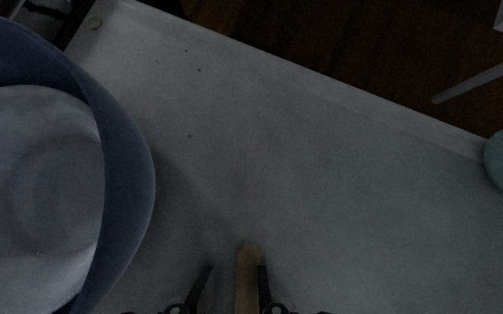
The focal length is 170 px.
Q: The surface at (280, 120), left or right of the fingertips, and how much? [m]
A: 0.035 meters right
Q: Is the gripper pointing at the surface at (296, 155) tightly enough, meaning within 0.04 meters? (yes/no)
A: no
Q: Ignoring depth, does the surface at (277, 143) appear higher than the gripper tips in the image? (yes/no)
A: yes
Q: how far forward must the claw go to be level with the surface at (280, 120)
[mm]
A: 5 millimeters
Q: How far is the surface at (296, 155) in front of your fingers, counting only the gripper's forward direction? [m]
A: 0.005 meters
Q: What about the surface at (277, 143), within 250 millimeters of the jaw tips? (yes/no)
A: yes
